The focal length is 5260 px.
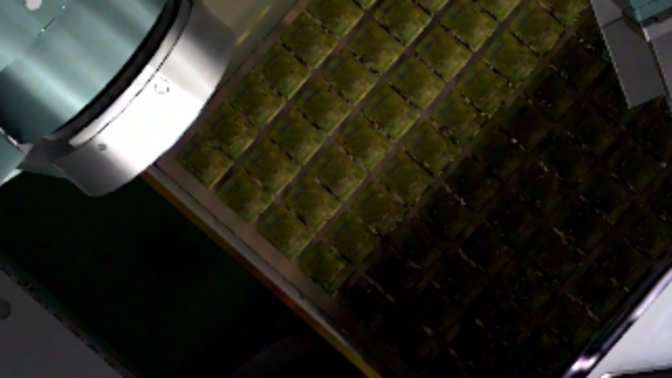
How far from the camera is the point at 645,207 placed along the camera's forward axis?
2808 millimetres

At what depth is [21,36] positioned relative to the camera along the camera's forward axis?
170.4 cm

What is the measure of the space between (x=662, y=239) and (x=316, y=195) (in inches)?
7.34

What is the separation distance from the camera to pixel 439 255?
2814mm

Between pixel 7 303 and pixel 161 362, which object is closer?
pixel 7 303

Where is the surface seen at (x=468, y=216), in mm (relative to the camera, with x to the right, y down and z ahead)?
(71, 15, 2814)

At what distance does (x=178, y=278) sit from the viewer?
295.5cm

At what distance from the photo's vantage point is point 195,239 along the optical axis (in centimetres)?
295.5

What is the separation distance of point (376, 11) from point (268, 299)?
0.211m

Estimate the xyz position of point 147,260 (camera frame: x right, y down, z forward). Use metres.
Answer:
(-0.106, 0.040, 2.956)

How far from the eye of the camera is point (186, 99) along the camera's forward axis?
1727 mm

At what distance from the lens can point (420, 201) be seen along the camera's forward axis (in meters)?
2.829

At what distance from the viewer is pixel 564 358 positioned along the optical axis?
9.206 ft

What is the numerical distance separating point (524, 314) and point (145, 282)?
0.836ft

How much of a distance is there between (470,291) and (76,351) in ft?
0.778

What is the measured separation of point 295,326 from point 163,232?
135mm

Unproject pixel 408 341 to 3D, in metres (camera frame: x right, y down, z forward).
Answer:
(0.038, 0.081, 2.808)

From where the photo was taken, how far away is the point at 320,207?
2.817 metres

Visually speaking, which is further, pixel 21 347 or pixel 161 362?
pixel 161 362

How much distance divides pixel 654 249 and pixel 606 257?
0.085 ft
